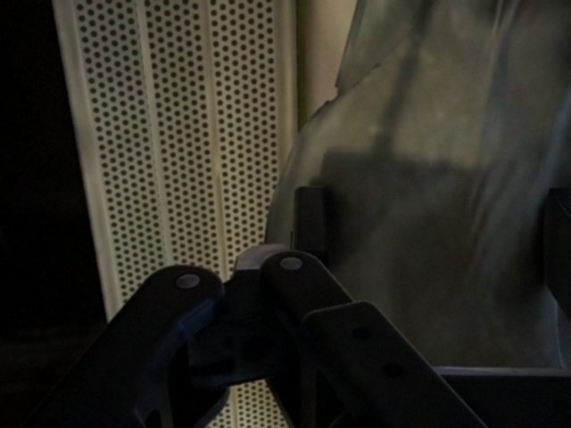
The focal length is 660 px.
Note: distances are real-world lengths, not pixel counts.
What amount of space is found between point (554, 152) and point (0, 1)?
0.877 meters

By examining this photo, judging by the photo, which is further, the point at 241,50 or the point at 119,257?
the point at 119,257

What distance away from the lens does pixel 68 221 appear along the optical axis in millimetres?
1010

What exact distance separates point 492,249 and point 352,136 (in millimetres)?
41

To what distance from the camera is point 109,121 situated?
33.8 centimetres

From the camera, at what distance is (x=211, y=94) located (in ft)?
1.116

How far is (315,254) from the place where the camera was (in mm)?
130

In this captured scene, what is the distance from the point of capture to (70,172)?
0.978 meters

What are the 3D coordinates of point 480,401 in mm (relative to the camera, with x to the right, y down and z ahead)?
(27, 26, 91)

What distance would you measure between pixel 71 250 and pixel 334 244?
0.939 m

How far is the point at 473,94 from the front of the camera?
0.135 m

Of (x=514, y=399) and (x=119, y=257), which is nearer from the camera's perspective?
(x=514, y=399)

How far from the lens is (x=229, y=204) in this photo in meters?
0.369

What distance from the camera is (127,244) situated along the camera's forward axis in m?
0.370

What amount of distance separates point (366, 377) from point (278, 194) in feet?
0.323

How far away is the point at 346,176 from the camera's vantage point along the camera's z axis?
0.155 meters

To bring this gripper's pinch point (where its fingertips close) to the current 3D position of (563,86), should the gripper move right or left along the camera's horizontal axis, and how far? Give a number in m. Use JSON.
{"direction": "right", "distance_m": 0.020}

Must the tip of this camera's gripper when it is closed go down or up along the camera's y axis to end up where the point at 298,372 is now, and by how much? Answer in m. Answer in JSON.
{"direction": "down", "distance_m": 0.029}

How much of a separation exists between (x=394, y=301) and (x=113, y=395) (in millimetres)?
80

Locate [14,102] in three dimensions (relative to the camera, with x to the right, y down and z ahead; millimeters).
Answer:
(-379, -157, 922)

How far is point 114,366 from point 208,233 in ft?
0.920

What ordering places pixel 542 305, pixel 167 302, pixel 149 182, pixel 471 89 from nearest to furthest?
pixel 167 302
pixel 471 89
pixel 542 305
pixel 149 182

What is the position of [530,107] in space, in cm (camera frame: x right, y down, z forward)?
(5.1, -2.2, 13.7)

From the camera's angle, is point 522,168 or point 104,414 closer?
point 104,414

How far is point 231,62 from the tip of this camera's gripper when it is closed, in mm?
193

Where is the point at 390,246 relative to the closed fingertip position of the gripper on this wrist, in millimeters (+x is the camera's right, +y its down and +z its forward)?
(-13, 6, -19)

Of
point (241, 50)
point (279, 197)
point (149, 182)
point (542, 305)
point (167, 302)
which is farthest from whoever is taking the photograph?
point (149, 182)
